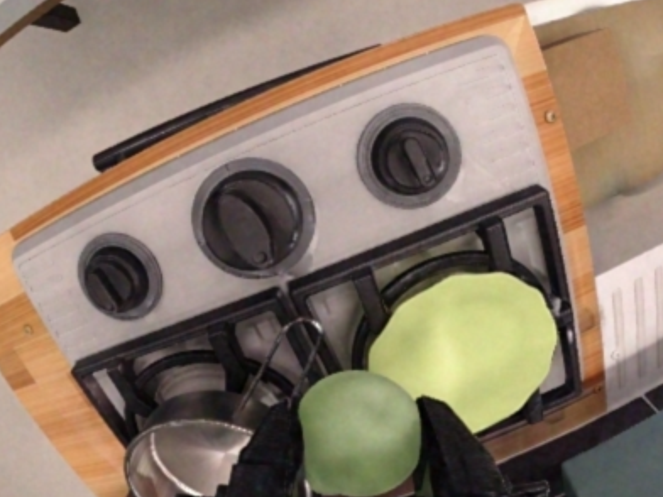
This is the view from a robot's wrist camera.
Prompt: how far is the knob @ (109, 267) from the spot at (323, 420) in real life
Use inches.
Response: ~5 in

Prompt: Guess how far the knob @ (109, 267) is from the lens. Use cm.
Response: ~20 cm

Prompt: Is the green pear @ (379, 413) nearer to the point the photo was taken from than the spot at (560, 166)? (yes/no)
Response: yes

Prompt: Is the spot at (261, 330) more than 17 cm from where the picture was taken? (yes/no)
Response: yes

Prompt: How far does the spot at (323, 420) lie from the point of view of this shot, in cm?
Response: ~12 cm

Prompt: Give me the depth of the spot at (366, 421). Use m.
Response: ~0.12 m

